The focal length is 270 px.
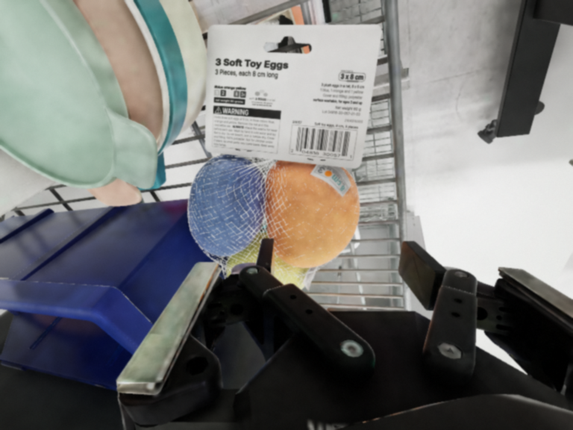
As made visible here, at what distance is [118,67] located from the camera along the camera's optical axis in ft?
0.36

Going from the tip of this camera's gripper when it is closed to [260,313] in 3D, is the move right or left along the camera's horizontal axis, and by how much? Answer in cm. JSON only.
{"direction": "left", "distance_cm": 4.2}

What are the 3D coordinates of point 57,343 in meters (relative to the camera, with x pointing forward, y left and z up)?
(0.294, 0.247, -0.139)

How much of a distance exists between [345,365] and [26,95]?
224mm

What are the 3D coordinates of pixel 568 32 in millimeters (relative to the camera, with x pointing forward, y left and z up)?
(646, -671, 434)

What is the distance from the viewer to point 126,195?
16.3 cm

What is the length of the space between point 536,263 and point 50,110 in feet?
4.76

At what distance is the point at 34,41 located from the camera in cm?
14.6

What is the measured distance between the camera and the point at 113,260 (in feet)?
0.61

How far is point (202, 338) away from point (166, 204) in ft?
0.59

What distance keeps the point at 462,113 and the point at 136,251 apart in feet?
3.07

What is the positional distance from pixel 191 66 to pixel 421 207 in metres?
1.05

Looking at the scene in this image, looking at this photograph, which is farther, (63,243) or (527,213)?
(527,213)

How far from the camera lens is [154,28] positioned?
0.12 meters

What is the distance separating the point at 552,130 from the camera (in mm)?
775

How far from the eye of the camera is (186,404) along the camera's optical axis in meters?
0.07

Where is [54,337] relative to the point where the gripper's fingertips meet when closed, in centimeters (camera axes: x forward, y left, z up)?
(13.0, 29.0, -11.4)

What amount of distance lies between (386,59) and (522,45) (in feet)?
2.36

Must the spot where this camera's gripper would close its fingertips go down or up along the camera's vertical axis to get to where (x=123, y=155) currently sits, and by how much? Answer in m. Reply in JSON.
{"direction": "up", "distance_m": 0.049}

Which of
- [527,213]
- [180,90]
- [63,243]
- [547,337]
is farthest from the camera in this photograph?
[527,213]

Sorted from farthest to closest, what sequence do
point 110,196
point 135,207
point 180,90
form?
1. point 135,207
2. point 110,196
3. point 180,90

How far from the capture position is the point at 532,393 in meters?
0.07

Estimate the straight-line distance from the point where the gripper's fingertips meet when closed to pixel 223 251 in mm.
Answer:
82

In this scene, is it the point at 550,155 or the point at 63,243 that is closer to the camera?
the point at 63,243

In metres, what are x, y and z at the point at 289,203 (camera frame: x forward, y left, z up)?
(0.166, -0.002, 0.007)

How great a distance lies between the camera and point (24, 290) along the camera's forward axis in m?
0.16

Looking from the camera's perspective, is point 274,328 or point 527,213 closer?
point 274,328
